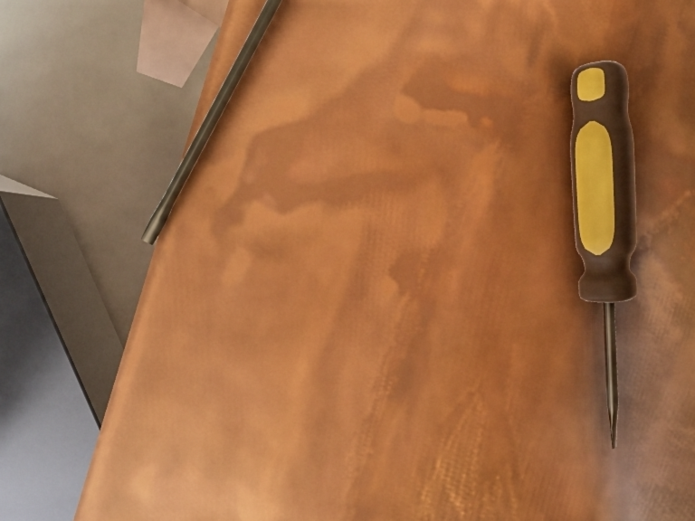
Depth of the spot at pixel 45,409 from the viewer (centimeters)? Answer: Roughly 70.2 cm.
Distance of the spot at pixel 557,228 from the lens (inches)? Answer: It's 10.2 in away.
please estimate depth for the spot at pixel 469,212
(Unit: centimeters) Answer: Roughly 25.6 cm from the viewpoint.
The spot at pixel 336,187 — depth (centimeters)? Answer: 25.0 cm, roughly.
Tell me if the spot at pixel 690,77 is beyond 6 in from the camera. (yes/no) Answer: Yes.
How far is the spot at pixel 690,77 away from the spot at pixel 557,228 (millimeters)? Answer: About 76 mm, straight-line.
